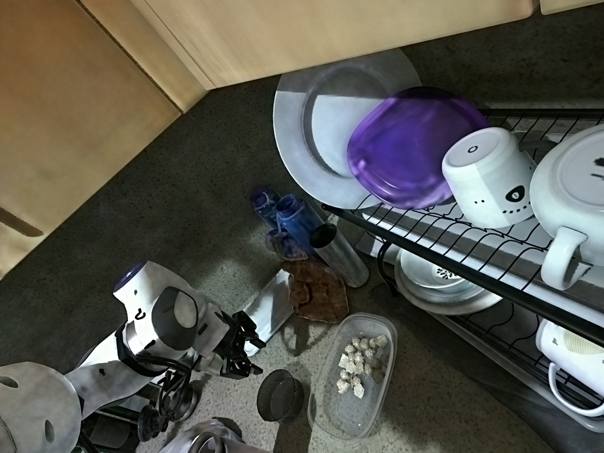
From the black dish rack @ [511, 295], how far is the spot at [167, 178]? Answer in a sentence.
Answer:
The distance of the black dish rack @ [511, 295] from the spot at [167, 178] is about 77.8 cm.
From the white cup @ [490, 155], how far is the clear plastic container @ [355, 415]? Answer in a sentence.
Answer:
The distance of the white cup @ [490, 155] from the clear plastic container @ [355, 415] is about 54.5 cm.
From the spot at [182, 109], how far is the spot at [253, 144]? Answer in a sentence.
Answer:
The distance of the spot at [182, 109] from the spot at [253, 144] is about 38.2 cm.
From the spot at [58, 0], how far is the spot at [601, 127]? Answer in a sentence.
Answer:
The distance of the spot at [58, 0] from the spot at [601, 127] is about 61.3 cm.
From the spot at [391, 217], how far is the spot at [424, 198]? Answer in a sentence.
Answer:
The distance of the spot at [391, 217] from the spot at [424, 198] is about 11.3 cm.
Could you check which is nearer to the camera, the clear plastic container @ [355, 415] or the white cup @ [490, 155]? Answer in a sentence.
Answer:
When the clear plastic container @ [355, 415] and the white cup @ [490, 155] are compared by distance to the camera, the closer is the white cup.
